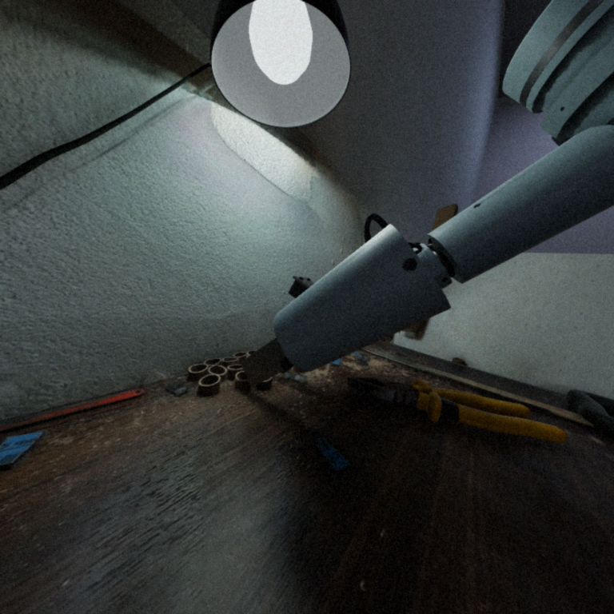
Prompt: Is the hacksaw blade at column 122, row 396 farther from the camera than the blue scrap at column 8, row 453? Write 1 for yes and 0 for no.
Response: 1

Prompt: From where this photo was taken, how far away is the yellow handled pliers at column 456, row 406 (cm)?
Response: 19.8 cm, roughly.

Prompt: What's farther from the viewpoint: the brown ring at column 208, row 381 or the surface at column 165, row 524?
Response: That would be the brown ring at column 208, row 381.

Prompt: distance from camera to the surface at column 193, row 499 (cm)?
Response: Maybe 10.7 cm.

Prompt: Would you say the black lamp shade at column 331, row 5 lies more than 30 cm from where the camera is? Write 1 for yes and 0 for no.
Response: 0

